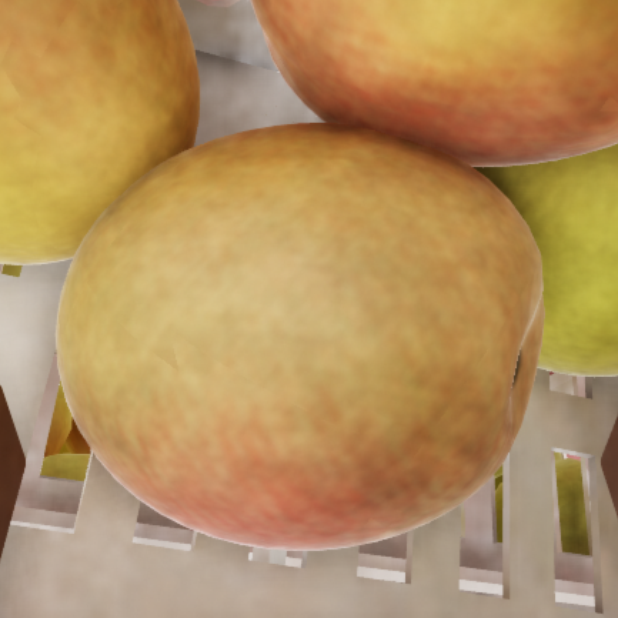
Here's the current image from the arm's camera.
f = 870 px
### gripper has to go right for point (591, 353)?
Yes

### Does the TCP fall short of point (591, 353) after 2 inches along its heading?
No

